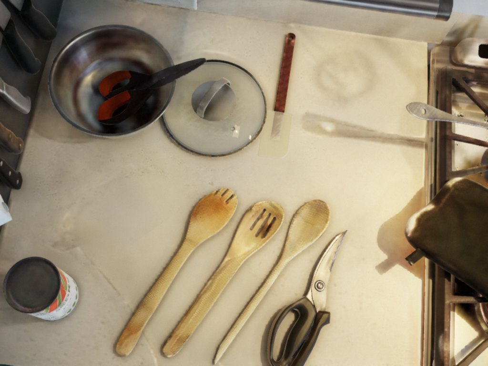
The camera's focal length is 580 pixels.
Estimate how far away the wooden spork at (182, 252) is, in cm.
87.5
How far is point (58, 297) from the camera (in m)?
0.774
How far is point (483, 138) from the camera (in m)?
1.024
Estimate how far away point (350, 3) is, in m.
0.425
